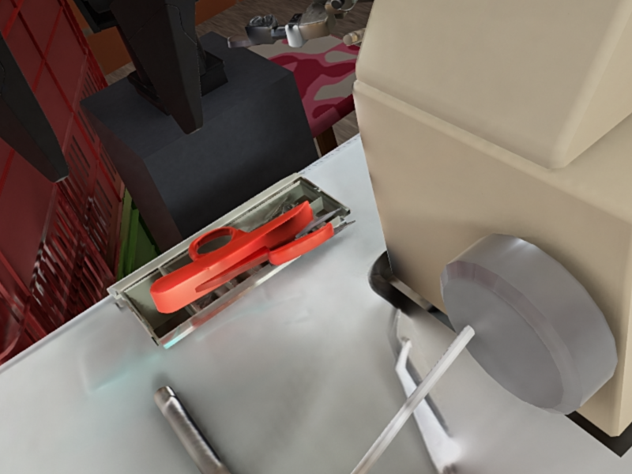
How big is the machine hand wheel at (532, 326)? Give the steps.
True size ≈ 6.2 cm
Edge pixels: (461, 252), (595, 392)
Apparent size = √((595 − 461)² + (392 − 252)²) = 194 px
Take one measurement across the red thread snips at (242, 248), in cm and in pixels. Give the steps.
True size ≈ 10.1 cm
Edge pixels: (150, 289), (313, 218)
Apparent size = √((313 − 150)² + (289 − 218)²) = 178 px
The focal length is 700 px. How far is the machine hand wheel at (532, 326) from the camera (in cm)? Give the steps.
Distance = focal length × true size / apparent size = 700 × 6.2 / 194 = 22.4 cm
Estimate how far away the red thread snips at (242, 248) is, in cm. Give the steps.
Distance = focal length × true size / apparent size = 700 × 10.1 / 178 = 39.7 cm
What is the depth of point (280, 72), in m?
0.572
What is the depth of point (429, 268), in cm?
32.6
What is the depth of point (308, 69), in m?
1.240
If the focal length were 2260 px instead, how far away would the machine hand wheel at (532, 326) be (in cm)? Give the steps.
Distance = focal length × true size / apparent size = 2260 × 6.2 / 194 = 72.2 cm
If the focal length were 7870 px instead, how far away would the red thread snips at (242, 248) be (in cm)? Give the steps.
Distance = focal length × true size / apparent size = 7870 × 10.1 / 178 = 446.6 cm
